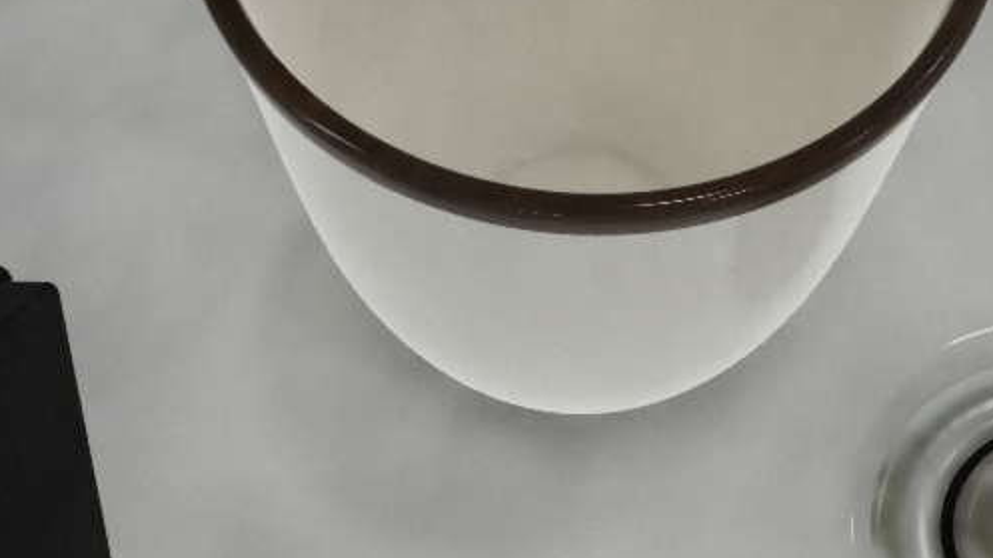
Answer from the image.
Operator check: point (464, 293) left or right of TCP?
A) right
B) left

B

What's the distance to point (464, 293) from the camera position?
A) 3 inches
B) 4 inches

B

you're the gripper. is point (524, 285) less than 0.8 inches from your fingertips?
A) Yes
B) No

B

